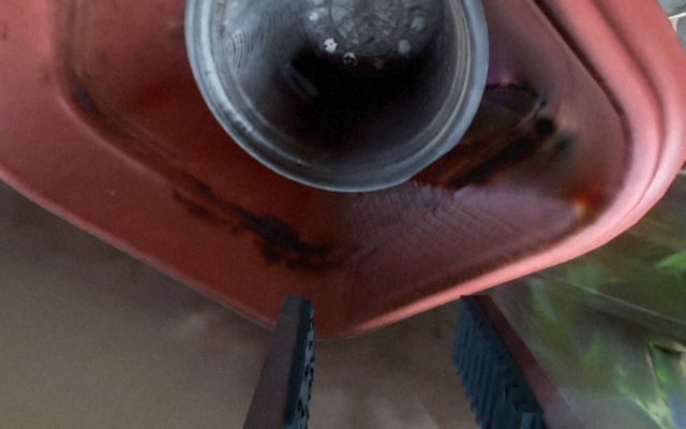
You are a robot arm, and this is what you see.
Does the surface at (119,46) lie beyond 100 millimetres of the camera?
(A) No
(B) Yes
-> B
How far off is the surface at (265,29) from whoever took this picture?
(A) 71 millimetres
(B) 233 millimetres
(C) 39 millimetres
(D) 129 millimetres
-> B
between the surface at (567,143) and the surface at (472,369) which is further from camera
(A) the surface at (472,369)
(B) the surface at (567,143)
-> B
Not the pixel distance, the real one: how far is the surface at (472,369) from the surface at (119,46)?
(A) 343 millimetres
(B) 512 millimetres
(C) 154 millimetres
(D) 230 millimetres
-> D
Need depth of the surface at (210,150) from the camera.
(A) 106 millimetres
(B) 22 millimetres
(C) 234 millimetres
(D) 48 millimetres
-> C
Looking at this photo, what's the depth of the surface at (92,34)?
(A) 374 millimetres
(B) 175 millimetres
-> B
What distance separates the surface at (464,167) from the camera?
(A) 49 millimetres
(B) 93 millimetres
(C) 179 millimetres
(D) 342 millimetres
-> C
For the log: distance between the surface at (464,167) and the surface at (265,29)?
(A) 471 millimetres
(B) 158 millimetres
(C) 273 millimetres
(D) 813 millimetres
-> B
